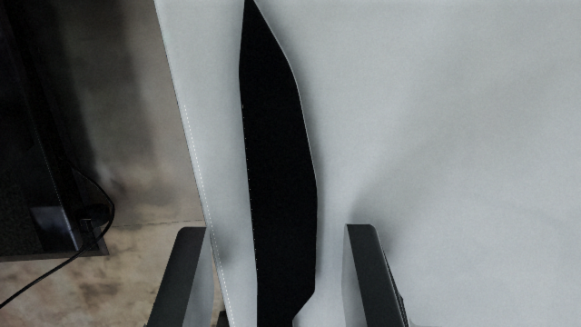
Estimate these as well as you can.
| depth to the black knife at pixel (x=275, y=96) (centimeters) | 8.9 |
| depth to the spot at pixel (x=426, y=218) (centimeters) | 10.5 |
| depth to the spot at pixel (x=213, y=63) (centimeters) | 9.0 |
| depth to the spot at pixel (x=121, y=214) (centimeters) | 115.5 |
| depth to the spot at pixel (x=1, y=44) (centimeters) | 83.0 |
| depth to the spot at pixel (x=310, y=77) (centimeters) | 9.1 |
